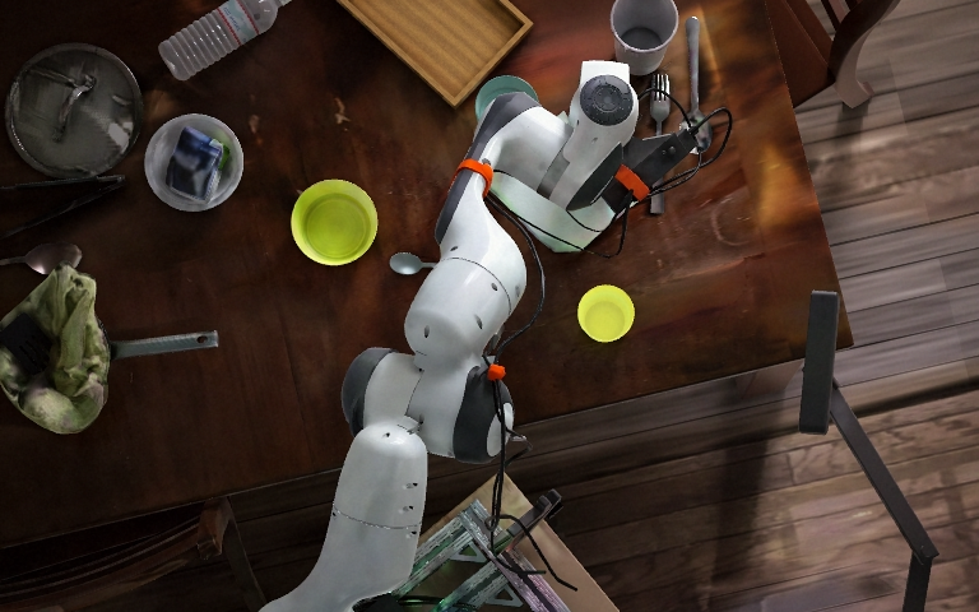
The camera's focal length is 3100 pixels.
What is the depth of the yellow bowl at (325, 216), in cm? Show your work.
Physical span ≈ 11.9 cm
Edge pixels: (290, 222), (377, 222)
Span in pixels = 377 − 290 = 87 px
Depth = focal length × physical span / span in pixels = 3100 × 11.9 / 87 = 424.0 cm
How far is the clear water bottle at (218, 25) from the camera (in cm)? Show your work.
Physical span ≈ 6.0 cm
Edge pixels: (210, 12), (233, 49)
Span in pixels = √((233 − 210)² + (49 − 12)²) = 44 px
Depth = focal length × physical span / span in pixels = 3100 × 6.0 / 44 = 422.7 cm
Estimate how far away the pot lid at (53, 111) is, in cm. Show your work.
Physical span ≈ 19.3 cm
Edge pixels: (4, 111), (142, 111)
Span in pixels = 142 − 4 = 138 px
Depth = focal length × physical span / span in pixels = 3100 × 19.3 / 138 = 433.6 cm
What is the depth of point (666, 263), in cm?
428.6
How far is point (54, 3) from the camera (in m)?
4.351
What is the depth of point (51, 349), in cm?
419.9
